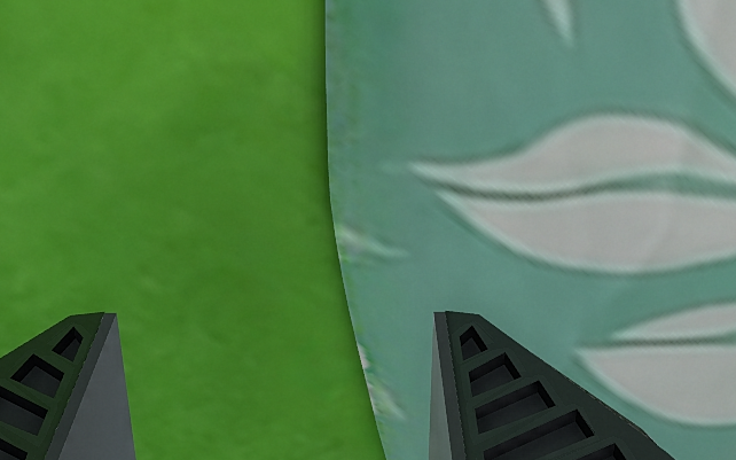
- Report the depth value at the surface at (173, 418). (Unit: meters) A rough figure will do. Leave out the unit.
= 0.17
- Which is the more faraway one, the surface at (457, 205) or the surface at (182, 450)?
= surface at (182, 450)
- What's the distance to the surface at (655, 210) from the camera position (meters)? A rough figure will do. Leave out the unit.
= 0.14
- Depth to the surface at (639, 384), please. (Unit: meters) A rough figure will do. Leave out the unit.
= 0.16
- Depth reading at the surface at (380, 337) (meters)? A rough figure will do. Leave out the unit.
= 0.15
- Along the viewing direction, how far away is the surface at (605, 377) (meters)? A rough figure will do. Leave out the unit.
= 0.16
